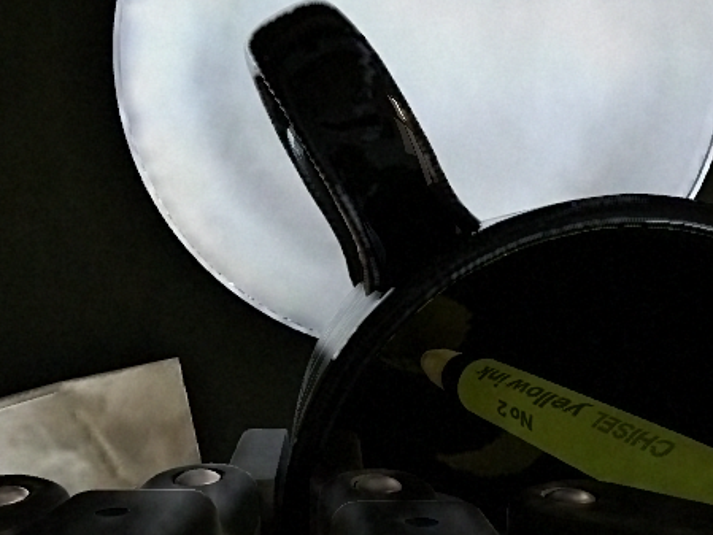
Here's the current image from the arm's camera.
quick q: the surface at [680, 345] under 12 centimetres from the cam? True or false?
False.

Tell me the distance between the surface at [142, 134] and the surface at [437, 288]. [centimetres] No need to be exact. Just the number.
20

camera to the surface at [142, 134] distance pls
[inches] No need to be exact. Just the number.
12

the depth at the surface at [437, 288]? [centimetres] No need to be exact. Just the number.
11

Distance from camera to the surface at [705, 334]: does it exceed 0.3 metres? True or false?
False.

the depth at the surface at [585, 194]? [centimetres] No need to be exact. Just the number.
31

